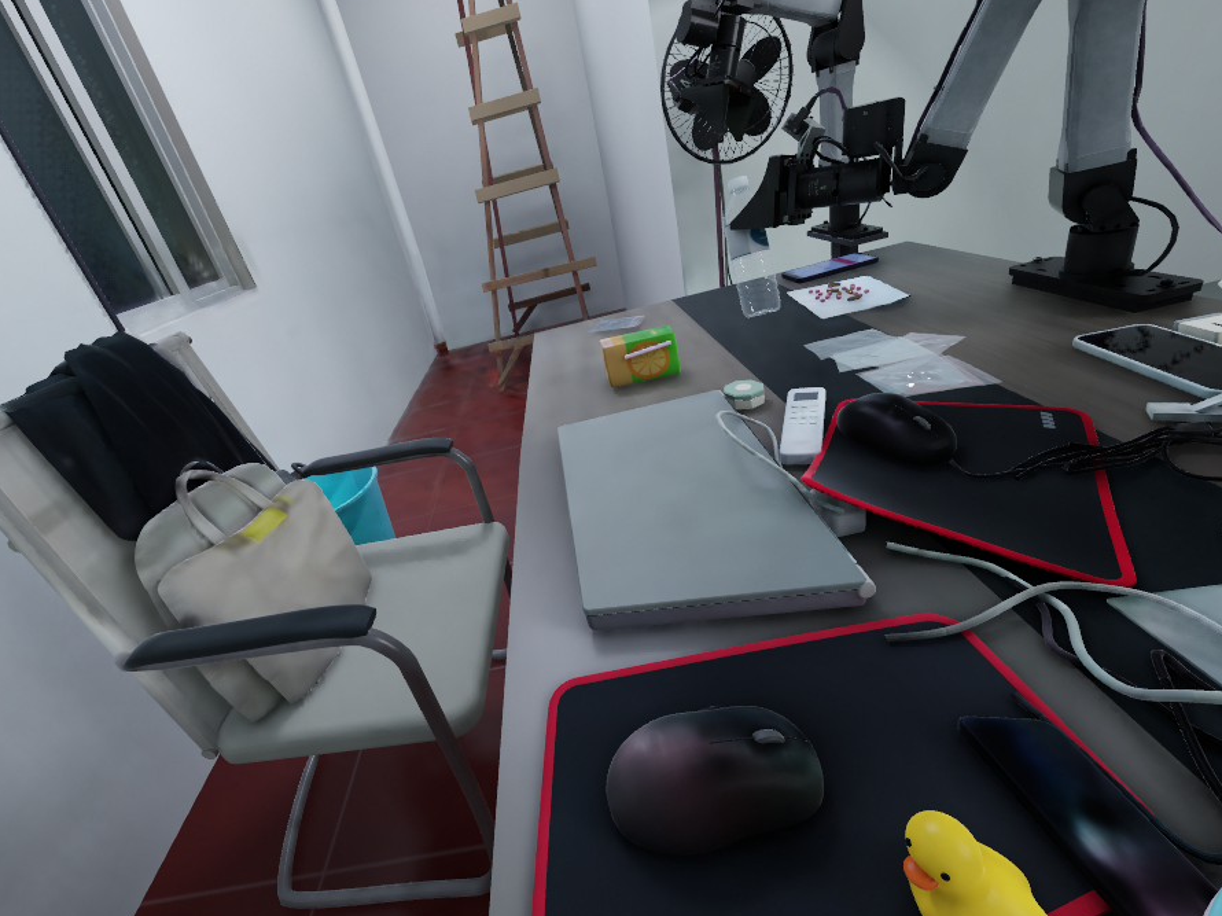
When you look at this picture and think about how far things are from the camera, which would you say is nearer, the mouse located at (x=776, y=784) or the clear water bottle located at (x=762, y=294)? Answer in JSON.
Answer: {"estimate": "mouse"}
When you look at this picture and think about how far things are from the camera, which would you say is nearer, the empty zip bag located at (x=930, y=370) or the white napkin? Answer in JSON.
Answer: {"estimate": "empty zip bag"}
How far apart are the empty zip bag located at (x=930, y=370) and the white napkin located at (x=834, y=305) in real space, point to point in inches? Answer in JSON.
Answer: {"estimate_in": 11.8}
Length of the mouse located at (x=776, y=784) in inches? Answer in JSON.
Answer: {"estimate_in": 4.4}
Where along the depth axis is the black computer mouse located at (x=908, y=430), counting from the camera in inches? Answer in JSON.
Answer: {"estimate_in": 19.1}
